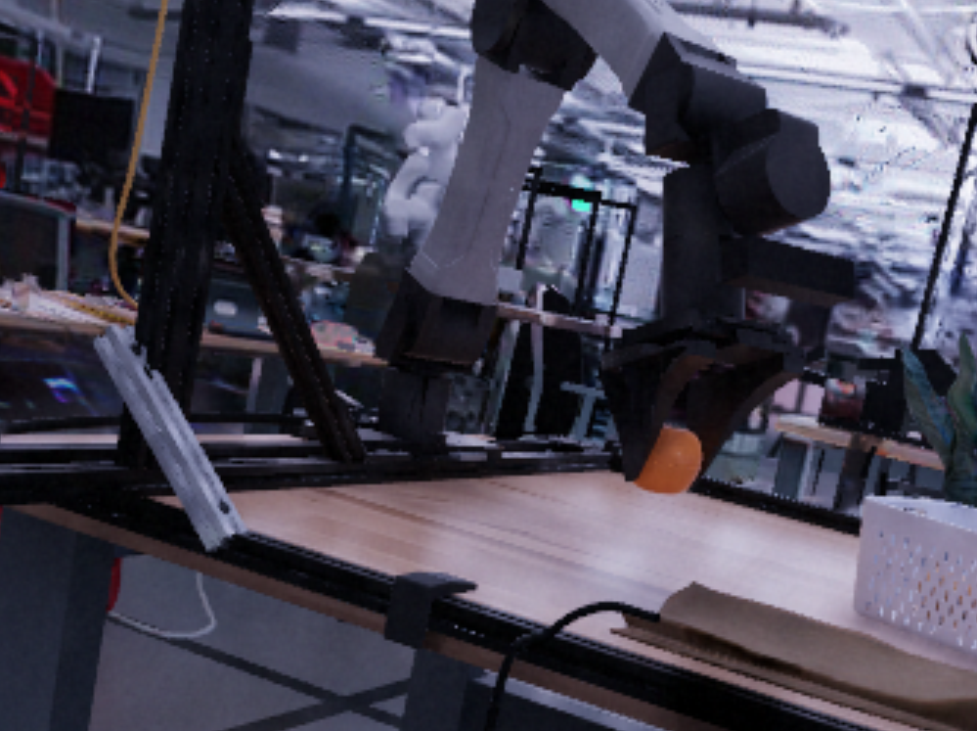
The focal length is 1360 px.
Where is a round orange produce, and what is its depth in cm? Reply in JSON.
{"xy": [670, 453], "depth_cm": 91.1}
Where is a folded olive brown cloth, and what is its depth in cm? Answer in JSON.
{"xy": [729, 647], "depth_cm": 77.7}
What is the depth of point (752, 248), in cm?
81.2
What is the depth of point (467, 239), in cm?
114.5
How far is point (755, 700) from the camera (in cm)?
71.2
